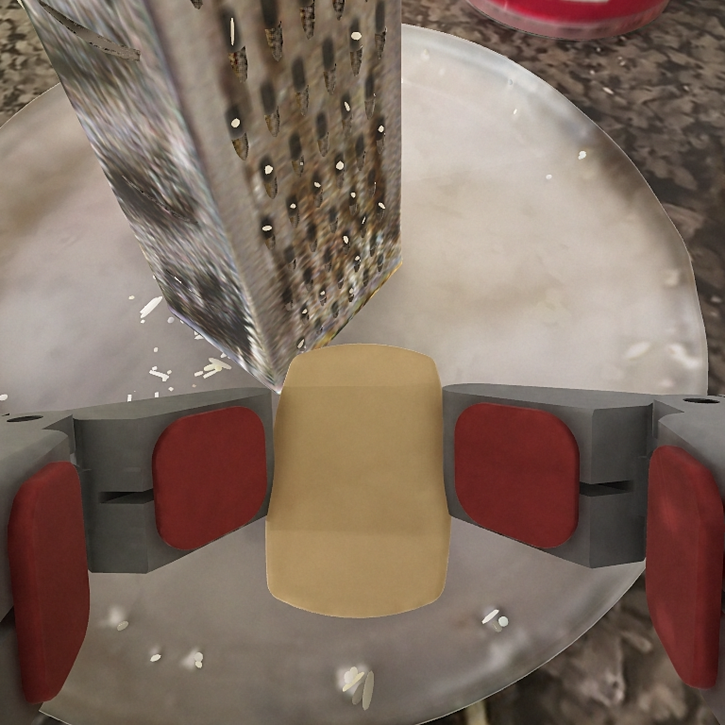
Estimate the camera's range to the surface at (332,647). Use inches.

5.9

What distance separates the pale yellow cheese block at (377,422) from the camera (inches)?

5.2

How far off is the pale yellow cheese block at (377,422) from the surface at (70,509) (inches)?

3.1

